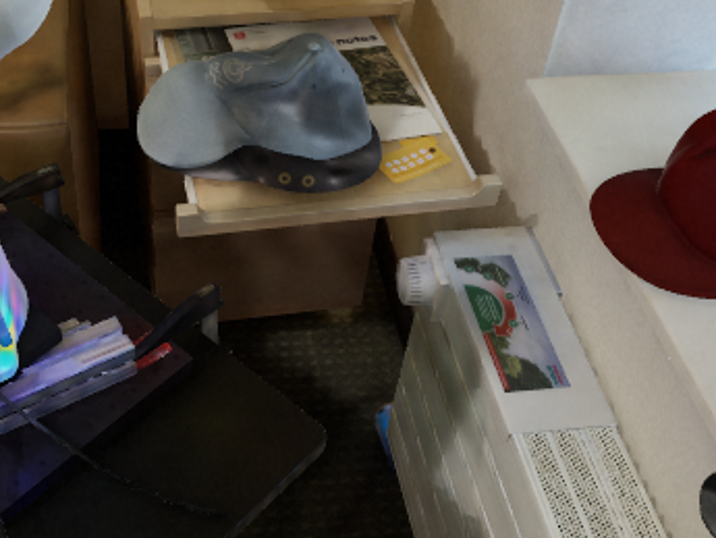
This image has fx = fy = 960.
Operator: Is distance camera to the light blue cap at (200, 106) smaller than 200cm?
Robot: yes
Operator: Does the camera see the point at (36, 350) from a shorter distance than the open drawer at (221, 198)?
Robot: yes
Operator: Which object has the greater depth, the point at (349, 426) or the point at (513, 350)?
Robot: the point at (349, 426)
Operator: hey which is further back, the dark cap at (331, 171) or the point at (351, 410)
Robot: the point at (351, 410)
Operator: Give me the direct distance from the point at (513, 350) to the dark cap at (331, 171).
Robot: 29.1cm
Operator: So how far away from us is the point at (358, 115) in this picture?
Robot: 114.0cm
